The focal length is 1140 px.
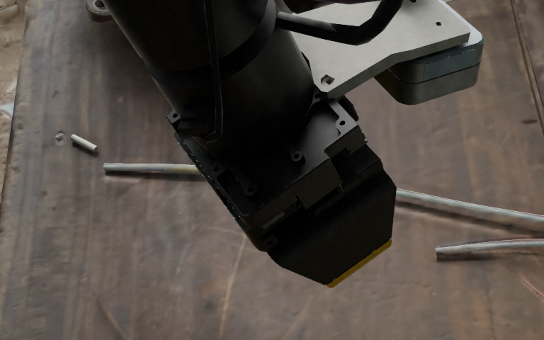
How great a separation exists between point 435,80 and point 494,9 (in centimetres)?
49.5

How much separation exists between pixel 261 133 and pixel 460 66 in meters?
0.094

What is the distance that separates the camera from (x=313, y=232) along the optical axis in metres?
0.473

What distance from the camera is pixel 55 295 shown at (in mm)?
791

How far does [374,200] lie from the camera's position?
476 millimetres

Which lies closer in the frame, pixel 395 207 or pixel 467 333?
pixel 467 333

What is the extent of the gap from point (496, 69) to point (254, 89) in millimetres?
510

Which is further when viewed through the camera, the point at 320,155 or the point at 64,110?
the point at 64,110

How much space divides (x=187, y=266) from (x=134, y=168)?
0.097m

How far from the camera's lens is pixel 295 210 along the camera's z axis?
46.3cm

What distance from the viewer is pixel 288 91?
1.475ft

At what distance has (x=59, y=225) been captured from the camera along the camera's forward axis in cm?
82.9

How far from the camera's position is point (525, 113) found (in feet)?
2.876

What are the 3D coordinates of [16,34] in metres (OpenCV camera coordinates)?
(-0.516, -0.274, 2.295)

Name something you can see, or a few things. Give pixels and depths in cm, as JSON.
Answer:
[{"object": "thin pale rod", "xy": [507, 212], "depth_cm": 80.4}]

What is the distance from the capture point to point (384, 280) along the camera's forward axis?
786 mm

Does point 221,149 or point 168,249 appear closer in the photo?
point 221,149

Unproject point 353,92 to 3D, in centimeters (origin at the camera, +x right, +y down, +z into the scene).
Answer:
(6.5, -6.1, 90.0)
